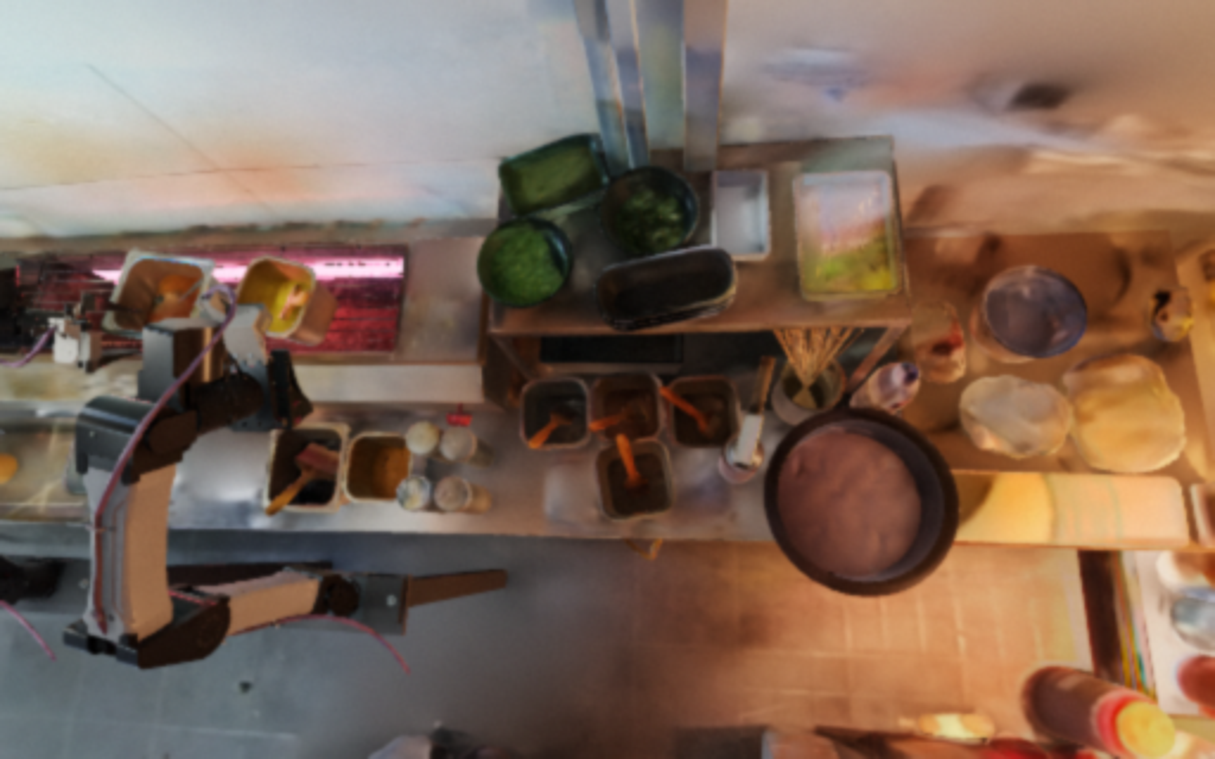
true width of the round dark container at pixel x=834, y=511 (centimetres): 30
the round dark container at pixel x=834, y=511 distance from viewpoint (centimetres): 112
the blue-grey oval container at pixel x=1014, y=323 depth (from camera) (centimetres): 123
